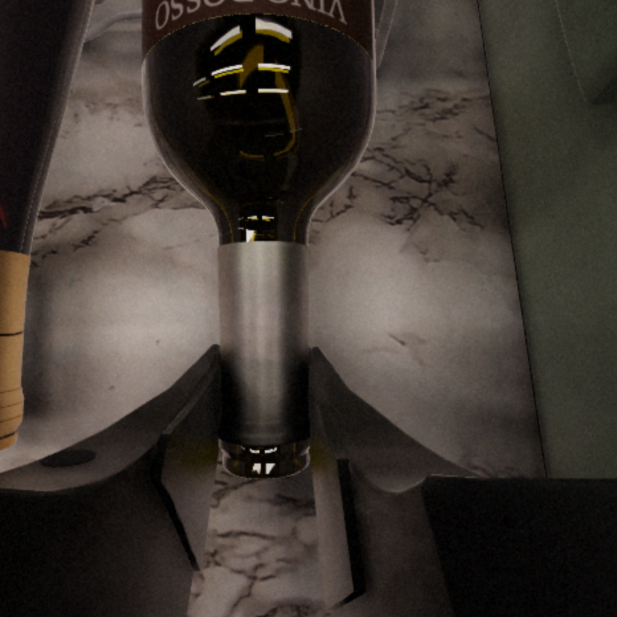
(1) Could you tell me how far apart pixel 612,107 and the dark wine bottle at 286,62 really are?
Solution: They're about 80 millimeters apart.
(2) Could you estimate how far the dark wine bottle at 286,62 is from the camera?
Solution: Looks like 106 millimeters.
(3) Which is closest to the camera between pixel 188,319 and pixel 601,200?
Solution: Pretty sure it's pixel 601,200.
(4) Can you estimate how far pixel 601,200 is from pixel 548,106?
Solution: Just about 41 millimeters.
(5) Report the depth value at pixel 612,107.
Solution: About 109 millimeters from the camera.
